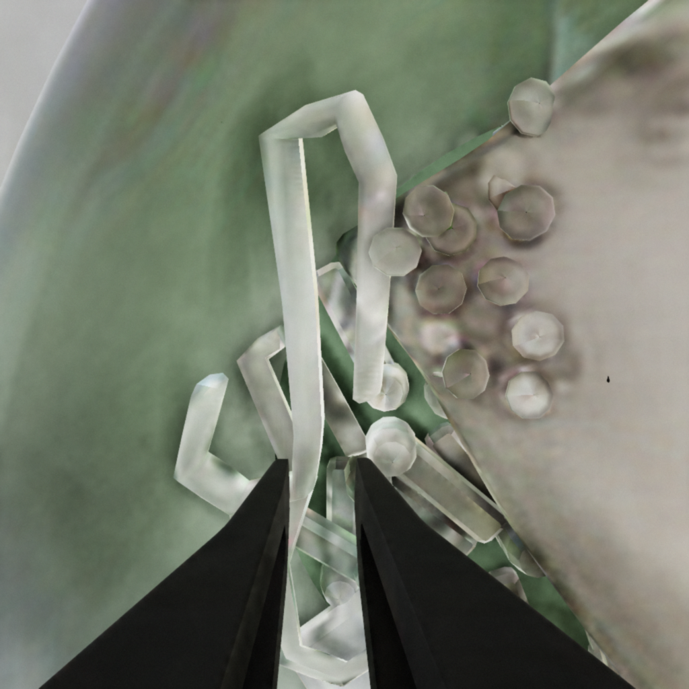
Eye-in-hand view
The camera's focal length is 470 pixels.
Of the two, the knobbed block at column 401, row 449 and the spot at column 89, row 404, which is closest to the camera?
spot at column 89, row 404
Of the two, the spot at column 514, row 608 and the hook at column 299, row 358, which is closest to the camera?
spot at column 514, row 608
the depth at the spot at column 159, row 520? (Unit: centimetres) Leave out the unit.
12.4
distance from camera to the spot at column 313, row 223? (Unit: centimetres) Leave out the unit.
13.5
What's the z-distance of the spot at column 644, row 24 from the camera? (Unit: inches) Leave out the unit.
3.2
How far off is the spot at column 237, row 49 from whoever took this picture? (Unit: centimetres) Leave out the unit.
7.9
